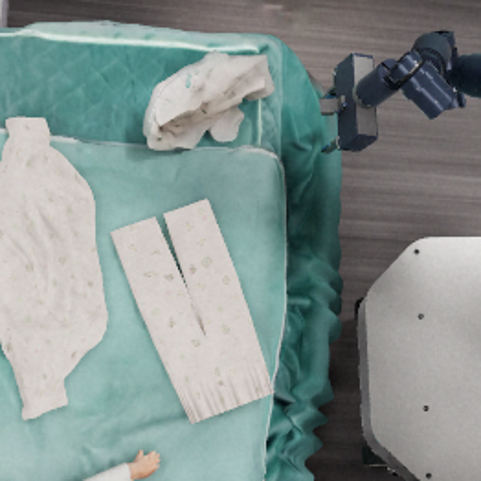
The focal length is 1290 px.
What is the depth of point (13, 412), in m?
2.309
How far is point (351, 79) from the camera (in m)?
2.328
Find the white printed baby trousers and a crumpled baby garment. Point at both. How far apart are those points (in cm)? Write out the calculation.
White printed baby trousers: pixel (180, 320), depth ≈ 237.1 cm
Crumpled baby garment: pixel (195, 98), depth ≈ 238.7 cm
Difference in the image plane ≈ 41.2 cm
Depth difference = 238.7 - 237.1 = 1.6 cm
Distance = √(difference in the image plane² + depth difference²) = √(41.2² + 1.6²) = 41.2 cm
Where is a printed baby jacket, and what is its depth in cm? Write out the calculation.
Pixel: (48, 254)
Edge pixels: (27, 117), (61, 405)
Size in the image = √((61 - 27)² + (405 - 117)²) = 290 px
Actual size ≈ 53.8 cm
Depth = focal length · actual size / size in the image = 1290 · 53.8 / 290 = 239.3 cm
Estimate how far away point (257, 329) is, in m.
2.430
